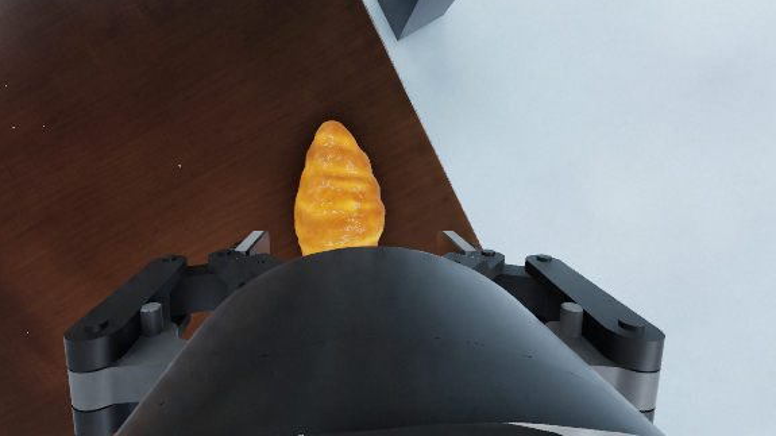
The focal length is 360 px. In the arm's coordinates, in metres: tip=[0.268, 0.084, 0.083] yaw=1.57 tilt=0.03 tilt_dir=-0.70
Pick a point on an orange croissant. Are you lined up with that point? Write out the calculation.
Orange croissant: at (342, 218)
Where the gripper would land: (352, 215)
Gap right in the picture ≈ -0.008 m
Gap up in the picture ≈ -0.002 m
Picture right, in the arm's axes = (cos(yaw), sin(yaw)) = (cos(1.57), sin(1.57)) = (0.001, 1.000)
Picture up, in the arm's axes = (-sin(yaw), cos(yaw)) = (-1.000, 0.001)
Move = gap right * picture right + gap up * picture up = -0.008 * (0.001, 1.000) + (-0.002) * (-1.000, 0.001) = (0.002, -0.008) m
Target = tip + move = (0.268, 0.084) + (0.002, -0.008) = (0.270, 0.076) m
Distance to move = sqrt(0.002^2 + (-0.008)^2) = 0.008 m
Lined up (within 0.02 m)? 0.008 < 0.02, so yes
